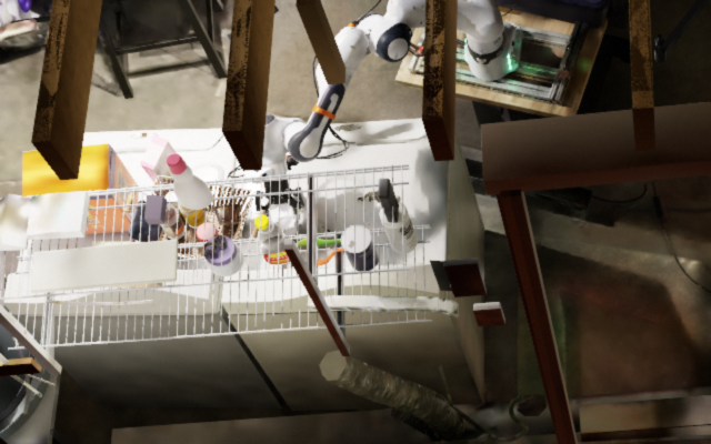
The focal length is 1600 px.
(1) What's the depth to the black stool @ (199, 33)? Reply in plain English.
Solution: The distance from the camera to the black stool @ (199, 33) is 6.15 m.
(2) The white box @ (59, 222) — depth? Reply in plain English.
Solution: In this image, the depth of the white box @ (59, 222) is roughly 4.29 m.
(3) Distance, the black stool @ (199, 33) to the white box @ (59, 222)? Reply in plain English.
Solution: Between the black stool @ (199, 33) and the white box @ (59, 222), the distance is 2.00 m.
(4) Looking at this photo, what's the depth of the surface at (31, 312)? Reply in plain English.
Solution: The surface at (31, 312) lies at roughly 5.01 m from the camera.
(5) In this picture, how far from the camera is the surface at (331, 305)? Reply in plain English.
Solution: The photo places the surface at (331, 305) at a depth of 4.46 m.
(6) Say the depth of the surface at (321, 268). Reply in plain English.
Solution: Seen from the camera, the surface at (321, 268) lies at a depth of 4.78 m.
(7) the depth at the surface at (454, 321)? Reply in plain English.
Solution: The photo places the surface at (454, 321) at a depth of 4.94 m.
(8) Estimate the real-world distance between the surface at (0, 139) and the surface at (248, 395). Reply in plain English.
Solution: The surface at (0, 139) and the surface at (248, 395) sit about 1.66 m from each other.
